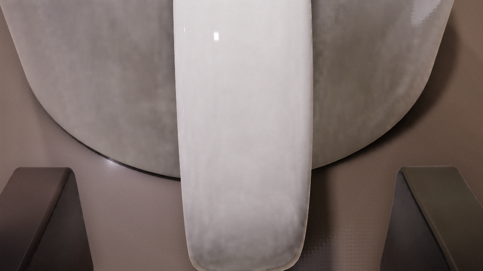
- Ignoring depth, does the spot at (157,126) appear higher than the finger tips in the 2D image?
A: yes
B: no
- A
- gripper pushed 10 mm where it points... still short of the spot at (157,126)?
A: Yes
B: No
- A
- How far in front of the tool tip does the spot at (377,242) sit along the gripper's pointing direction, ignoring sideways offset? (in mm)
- 17 mm
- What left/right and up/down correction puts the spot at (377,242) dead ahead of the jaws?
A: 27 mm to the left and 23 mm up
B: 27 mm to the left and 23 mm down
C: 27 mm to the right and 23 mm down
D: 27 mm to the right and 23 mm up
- C
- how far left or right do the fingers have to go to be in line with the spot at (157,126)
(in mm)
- 16 mm to the left
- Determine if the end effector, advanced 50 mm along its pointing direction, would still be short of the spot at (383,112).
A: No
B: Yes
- A
